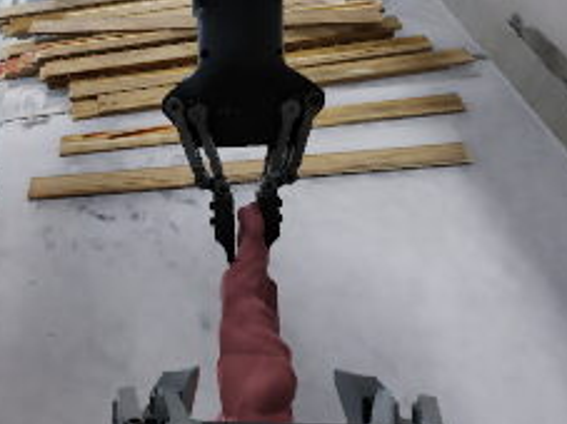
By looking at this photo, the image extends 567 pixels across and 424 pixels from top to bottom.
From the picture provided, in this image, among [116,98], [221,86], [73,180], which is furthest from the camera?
[116,98]

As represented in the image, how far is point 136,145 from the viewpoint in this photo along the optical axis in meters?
0.480

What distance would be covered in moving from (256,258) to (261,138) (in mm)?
69

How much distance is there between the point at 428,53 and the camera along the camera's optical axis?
2.007ft

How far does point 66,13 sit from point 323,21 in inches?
15.79

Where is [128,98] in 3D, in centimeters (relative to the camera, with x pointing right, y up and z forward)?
(-21.0, 14.9, 51.6)

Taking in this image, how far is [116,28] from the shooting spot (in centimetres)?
56.2

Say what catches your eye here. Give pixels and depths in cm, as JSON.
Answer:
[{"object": "light brown wooden stick", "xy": [131, 23], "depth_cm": 57.2}, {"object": "pink cloth", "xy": [251, 327], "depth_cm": 22.4}, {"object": "wooden slat", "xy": [51, 68], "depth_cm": 52.2}]

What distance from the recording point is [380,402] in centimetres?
13.5

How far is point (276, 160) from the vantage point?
23.8 cm

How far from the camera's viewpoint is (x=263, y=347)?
222mm

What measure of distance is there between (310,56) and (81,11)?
374 millimetres

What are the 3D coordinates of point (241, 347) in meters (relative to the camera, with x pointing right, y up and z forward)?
(-0.026, -0.074, 0.221)

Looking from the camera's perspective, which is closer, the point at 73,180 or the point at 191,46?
the point at 73,180

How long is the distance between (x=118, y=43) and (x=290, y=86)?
429 mm

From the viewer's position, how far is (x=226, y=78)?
0.747ft

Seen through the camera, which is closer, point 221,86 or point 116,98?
point 221,86

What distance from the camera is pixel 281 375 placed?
0.219 meters
